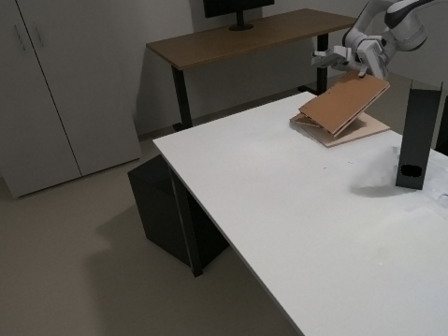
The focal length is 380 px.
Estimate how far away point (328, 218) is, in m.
1.03
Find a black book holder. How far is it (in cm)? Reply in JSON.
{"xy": [421, 133], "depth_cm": 100.6}
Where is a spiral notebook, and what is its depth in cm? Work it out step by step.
Pixel: (361, 90)
Endpoints: (315, 121), (369, 75)
Size in pixels = sqrt((369 - 315)^2 + (121 - 75)^2) = 71 px
Real size ≈ 26.7 cm
Depth = focal length * real size / size in pixels = 380 * 26.7 / 71 = 142.9 cm
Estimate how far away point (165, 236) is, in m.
1.96
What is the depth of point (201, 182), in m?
1.25
